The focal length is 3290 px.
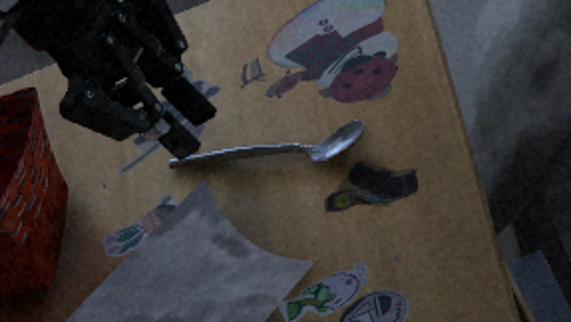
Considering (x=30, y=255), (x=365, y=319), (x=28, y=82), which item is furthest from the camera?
(x=28, y=82)

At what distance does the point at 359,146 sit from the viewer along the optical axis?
228.1 cm

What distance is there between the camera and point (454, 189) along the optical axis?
7.216ft

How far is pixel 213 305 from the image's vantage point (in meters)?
2.199

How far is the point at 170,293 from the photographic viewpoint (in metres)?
2.228

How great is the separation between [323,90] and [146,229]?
16.6 centimetres

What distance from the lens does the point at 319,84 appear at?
2358mm

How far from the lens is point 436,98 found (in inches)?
90.12

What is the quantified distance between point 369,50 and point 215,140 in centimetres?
12.8

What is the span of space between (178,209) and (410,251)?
0.686 feet

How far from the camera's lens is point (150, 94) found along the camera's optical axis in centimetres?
227.4

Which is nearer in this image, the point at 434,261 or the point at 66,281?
the point at 434,261

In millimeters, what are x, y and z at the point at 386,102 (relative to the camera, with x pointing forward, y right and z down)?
(2308, 71, -41)

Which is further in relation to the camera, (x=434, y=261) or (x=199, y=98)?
(x=199, y=98)

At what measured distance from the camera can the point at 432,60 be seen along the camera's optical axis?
2326 millimetres

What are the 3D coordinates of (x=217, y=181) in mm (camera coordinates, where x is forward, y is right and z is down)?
(2313, -48, 15)

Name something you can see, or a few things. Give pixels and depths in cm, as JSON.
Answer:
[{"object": "paper towel", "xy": [227, 299], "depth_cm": 219.8}, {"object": "steel spoon", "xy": [347, 136], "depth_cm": 228.4}]

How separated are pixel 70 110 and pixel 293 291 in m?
0.201
